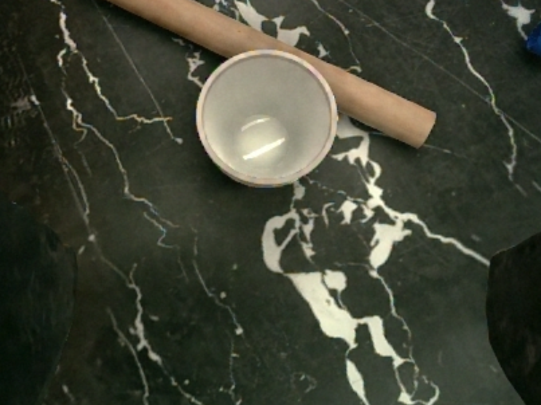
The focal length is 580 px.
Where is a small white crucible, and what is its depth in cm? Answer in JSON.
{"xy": [285, 125], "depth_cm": 22.2}
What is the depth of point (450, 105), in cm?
22.7
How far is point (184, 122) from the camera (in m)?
0.23
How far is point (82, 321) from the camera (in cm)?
20.5
